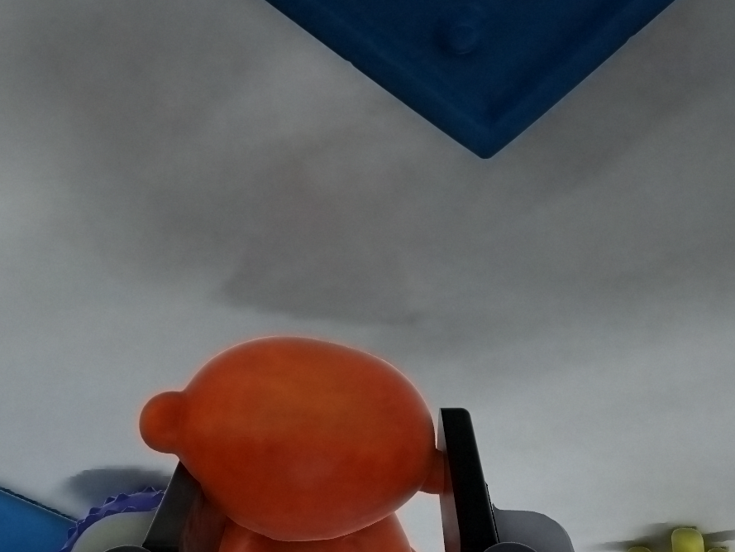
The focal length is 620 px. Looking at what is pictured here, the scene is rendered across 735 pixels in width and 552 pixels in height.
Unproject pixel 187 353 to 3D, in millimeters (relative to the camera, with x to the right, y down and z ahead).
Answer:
(-70, 30, 240)

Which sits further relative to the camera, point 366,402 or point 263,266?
point 263,266

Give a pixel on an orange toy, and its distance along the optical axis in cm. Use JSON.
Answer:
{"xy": [343, 453], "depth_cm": 10.7}

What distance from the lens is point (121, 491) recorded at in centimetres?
34.3

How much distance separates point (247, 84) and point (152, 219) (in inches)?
2.32

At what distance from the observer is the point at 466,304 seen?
0.677ft

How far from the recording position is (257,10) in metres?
0.139

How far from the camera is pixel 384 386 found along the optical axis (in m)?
0.116

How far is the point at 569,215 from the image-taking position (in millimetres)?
175

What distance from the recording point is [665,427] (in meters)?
0.255

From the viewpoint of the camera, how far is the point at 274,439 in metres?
0.105

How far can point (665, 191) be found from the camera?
0.166 meters

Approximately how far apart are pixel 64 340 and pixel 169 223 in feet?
0.280

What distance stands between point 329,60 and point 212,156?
0.045 m

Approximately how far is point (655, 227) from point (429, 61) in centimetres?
11.6

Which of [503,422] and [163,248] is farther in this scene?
[503,422]

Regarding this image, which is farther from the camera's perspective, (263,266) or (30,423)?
(30,423)

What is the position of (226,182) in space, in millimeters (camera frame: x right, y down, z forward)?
(-40, -26, 176)
